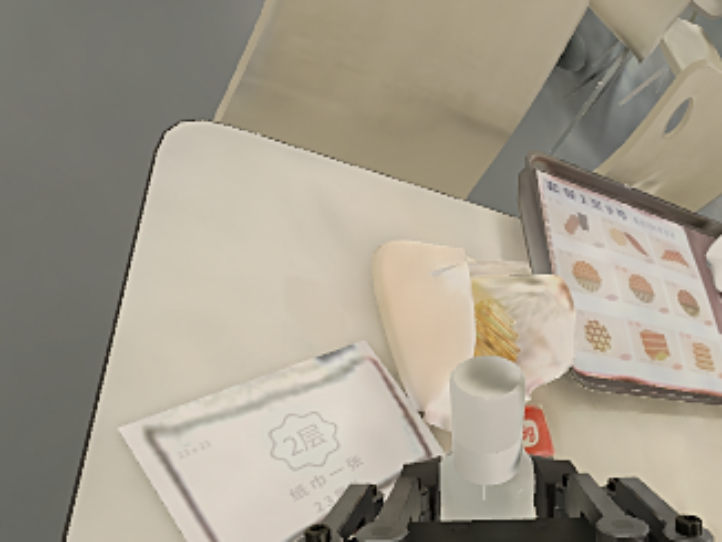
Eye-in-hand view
**Question:** What's the z-distance of the cream food wrapper @ (426, 350) from the camera? Measure in cm. Roughly is fine. Number only.
**Answer:** 41

**Question:** Which of these is closer to the viewer: the spot at (235, 131) or the printed tray liner @ (614, 266)?
**Answer:** spot at (235, 131)

**Question:** Measure how far the cream food wrapper @ (426, 350) and the printed tray liner @ (614, 266) are from each other. Measure in cm. Roughly is fine. Number only.
**Answer:** 32

**Question:** Find the depth of the spot at (707, 470). Measure in cm. Roughly is fine. Number only.
**Answer:** 51

**Question:** So how much further back is the spot at (441, 197) than the spot at (269, 279), then? Measure in cm. Roughly is fine. Number only.
**Answer:** 12

